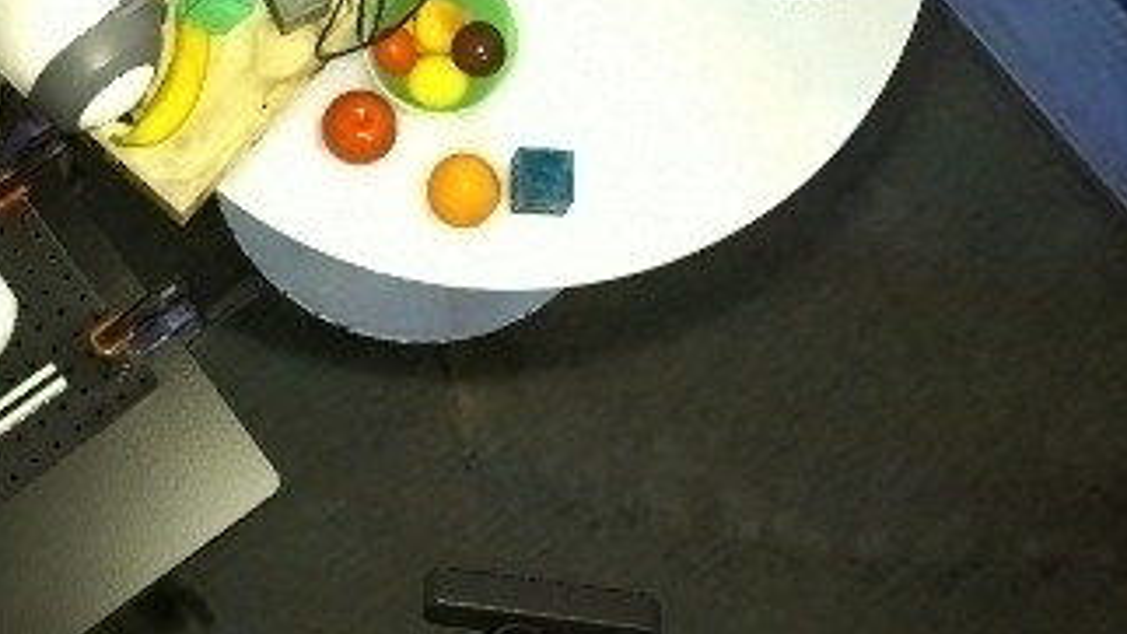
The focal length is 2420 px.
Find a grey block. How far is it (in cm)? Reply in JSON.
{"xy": [288, 1], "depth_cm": 236.3}
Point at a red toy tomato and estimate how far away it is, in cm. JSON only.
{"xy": [365, 124], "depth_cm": 231.2}
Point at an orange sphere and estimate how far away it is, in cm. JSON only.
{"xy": [453, 190], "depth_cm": 229.5}
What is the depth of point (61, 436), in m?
2.301
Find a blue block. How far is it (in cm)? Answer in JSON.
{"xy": [530, 194], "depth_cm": 231.3}
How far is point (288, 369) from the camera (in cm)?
337.8
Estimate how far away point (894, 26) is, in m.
2.432
